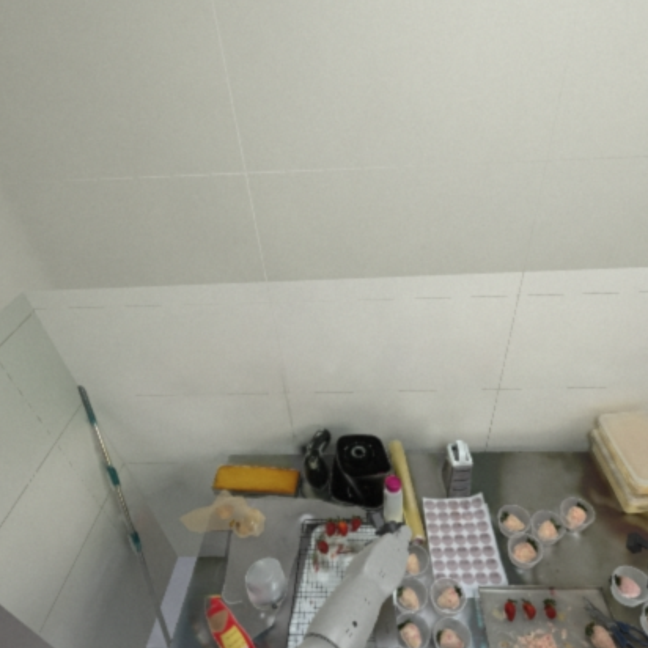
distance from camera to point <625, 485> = 4 feet
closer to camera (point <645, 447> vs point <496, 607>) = Point <496, 607>
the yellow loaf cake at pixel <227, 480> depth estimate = 5 feet
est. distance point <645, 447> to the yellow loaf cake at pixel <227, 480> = 4 feet
